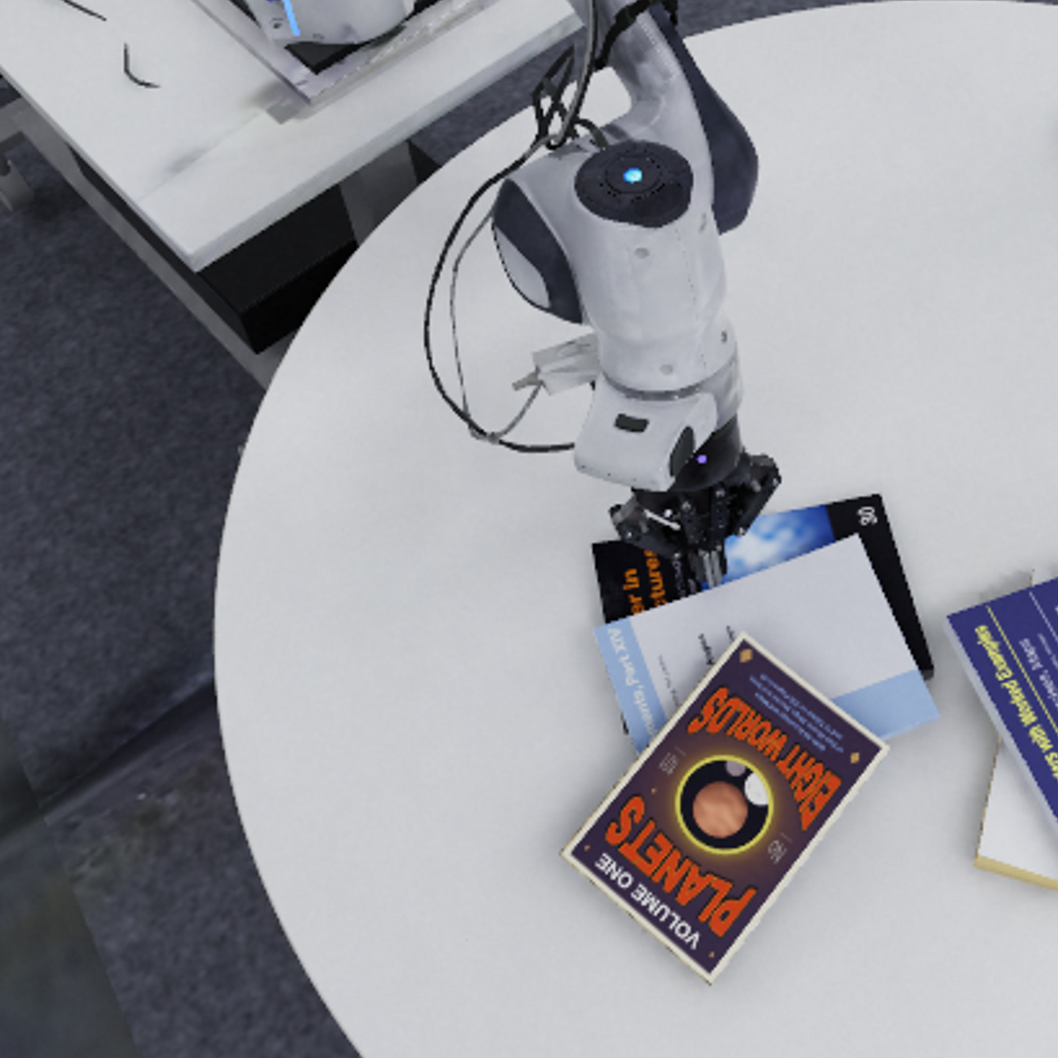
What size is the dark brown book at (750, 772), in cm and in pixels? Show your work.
True span ~ 19.7 cm
Edge pixels: (634, 920), (815, 691)
Span in pixels = sqrt((815 - 634)**2 + (920 - 691)**2) = 292 px
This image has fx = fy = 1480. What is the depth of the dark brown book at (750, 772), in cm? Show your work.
Depth = focal length * true span / span in pixels = 1480 * 19.7 / 292 = 99.8 cm
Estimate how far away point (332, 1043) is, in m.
1.678
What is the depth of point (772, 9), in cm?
257.7
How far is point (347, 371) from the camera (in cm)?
128.7
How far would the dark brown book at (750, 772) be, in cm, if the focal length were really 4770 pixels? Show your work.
Depth = focal length * true span / span in pixels = 4770 * 19.7 / 292 = 321.8 cm
